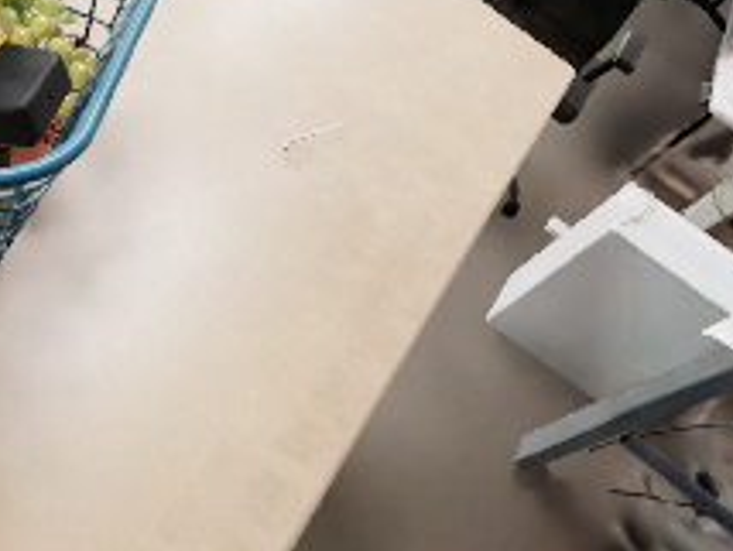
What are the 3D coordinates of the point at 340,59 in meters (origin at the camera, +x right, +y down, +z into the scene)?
(-0.037, -0.251, 0.707)

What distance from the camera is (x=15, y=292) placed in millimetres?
398

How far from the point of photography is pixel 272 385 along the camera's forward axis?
463 mm

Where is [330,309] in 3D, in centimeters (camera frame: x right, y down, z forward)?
(-3.7, 2.5, 52.3)

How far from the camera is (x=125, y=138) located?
50.7cm

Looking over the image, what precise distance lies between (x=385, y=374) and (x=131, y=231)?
23.1 centimetres

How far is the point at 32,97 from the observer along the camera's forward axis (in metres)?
0.283

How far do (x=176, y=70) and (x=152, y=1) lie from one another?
236 mm

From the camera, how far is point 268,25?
2.229 feet

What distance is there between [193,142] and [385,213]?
0.195m

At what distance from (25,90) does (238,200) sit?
0.257 meters

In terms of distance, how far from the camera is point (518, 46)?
3.000 ft

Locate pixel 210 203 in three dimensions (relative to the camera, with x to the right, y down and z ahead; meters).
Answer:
(-0.138, -0.064, 0.517)

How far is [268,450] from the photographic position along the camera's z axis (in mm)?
437

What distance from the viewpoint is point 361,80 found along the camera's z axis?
70.5 cm

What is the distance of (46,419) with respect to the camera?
37.2cm
